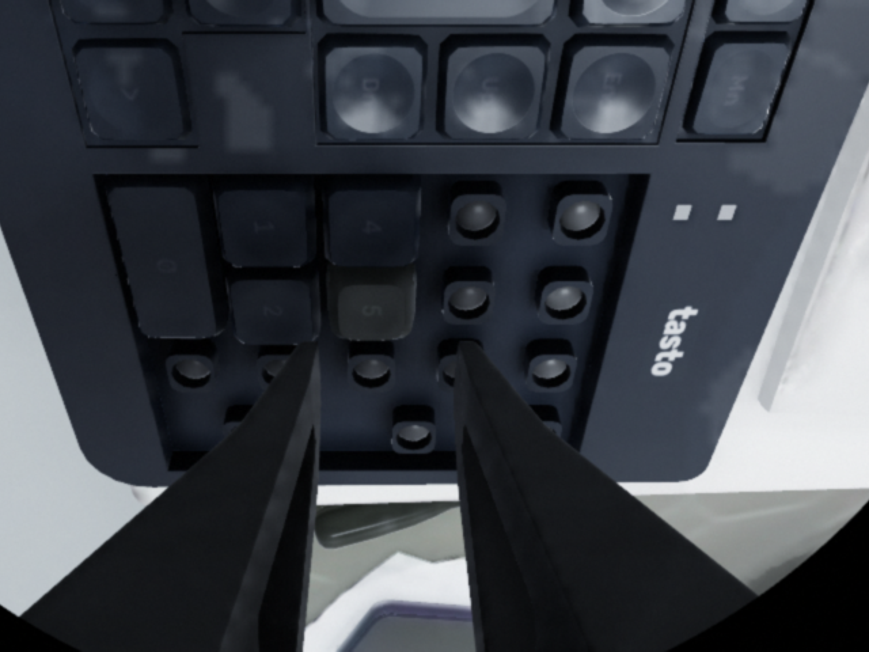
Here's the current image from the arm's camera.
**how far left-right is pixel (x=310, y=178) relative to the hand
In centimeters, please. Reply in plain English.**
The arm's lateral step to align the jaws with pixel (x=310, y=178) is 1.4 centimeters to the left.

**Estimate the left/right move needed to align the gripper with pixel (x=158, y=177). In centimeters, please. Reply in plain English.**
The side-to-side move that centers the gripper on pixel (x=158, y=177) is 4.0 centimeters to the left.

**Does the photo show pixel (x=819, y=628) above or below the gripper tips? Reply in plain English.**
In the photo, pixel (x=819, y=628) is below the gripper tips.

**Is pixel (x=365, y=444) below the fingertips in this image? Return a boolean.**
True.

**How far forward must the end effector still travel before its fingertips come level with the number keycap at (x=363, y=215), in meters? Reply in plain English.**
The approach-axis offset between the TCP and the number keycap at (x=363, y=215) is 0.016 meters.

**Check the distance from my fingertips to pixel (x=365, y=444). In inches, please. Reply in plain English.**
The distance from the fingertips to pixel (x=365, y=444) is 2.1 inches.

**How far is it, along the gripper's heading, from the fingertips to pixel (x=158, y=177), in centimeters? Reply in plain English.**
Along where the gripper points, the separation between its tips and pixel (x=158, y=177) is 1.9 centimeters.

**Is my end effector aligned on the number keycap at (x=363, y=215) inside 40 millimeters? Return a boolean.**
True

